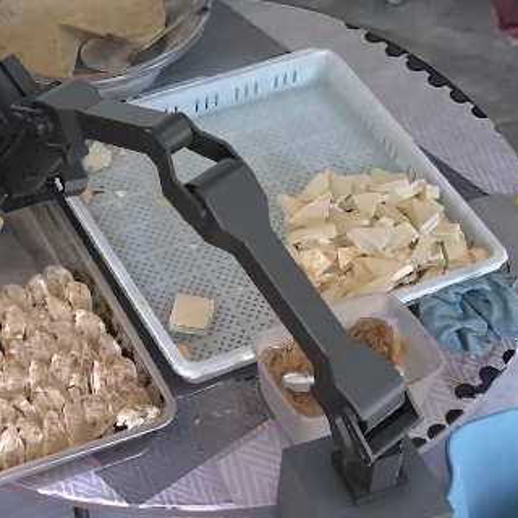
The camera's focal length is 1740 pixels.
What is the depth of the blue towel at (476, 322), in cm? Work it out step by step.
True span ≈ 9.5 cm
Endpoints: (462, 281), (487, 352)
Span in pixels = √((487 − 462)² + (352 − 281)²) = 75 px
Distance = focal length × true span / span in pixels = 1740 × 9.5 / 75 = 220.4 cm
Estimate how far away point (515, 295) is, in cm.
222.3
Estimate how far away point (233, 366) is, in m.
2.121
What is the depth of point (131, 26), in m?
2.520
